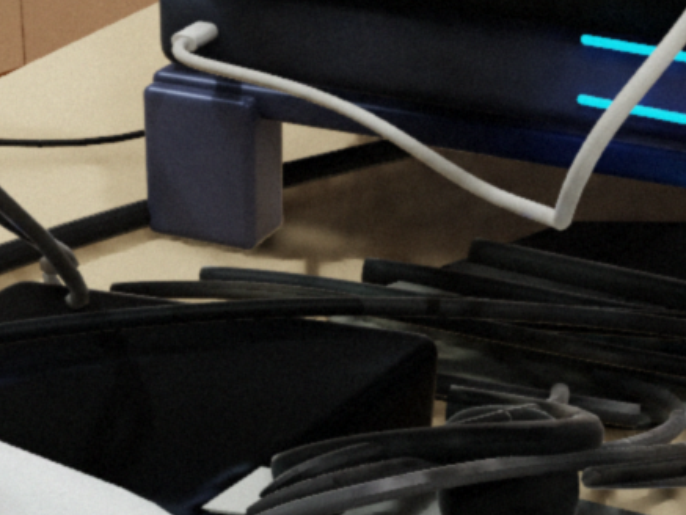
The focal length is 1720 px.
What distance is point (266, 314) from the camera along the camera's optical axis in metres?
0.536

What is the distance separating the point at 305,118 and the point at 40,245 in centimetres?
20.9

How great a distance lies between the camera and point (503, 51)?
63.4 cm

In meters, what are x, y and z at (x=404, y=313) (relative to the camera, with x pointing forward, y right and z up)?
(0.549, 0.020, -0.018)

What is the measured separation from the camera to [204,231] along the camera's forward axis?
0.705m

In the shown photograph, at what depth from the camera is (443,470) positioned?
0.450 meters

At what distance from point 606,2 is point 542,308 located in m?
0.125

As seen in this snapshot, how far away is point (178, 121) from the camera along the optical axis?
2.266 ft

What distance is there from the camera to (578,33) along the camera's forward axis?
627 millimetres

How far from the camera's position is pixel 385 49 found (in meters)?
0.654

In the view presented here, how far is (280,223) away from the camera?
0.721 meters

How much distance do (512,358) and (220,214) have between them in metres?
0.150

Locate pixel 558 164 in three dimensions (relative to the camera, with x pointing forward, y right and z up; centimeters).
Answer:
(63.8, 8.0, 3.5)

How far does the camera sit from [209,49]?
68.6 cm

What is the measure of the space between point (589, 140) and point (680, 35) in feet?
0.105

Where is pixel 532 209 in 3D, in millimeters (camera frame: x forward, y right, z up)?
(475, 53, 13)
